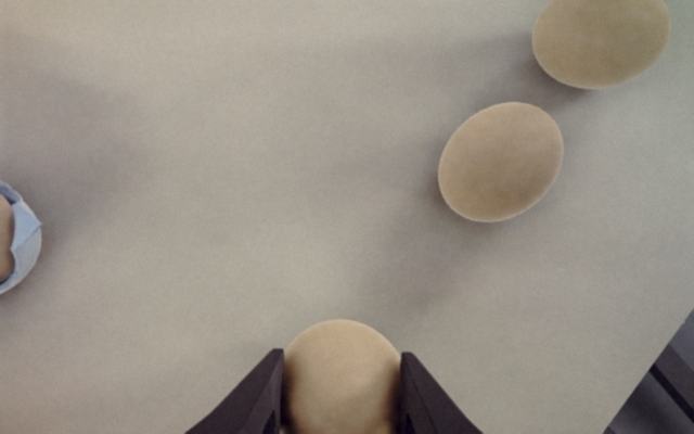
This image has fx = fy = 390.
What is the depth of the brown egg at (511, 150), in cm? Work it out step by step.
Physical size ≈ 4.6 cm
Edges: (453, 209), (548, 114)
Size in pixels = sqrt((548 - 453)^2 + (209 - 114)^2) = 134 px
Distance = focal length * physical size / size in pixels = 390 * 4.6 / 134 = 13.4 cm
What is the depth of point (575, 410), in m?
0.152
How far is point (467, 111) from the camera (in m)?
0.175
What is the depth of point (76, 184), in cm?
16.6
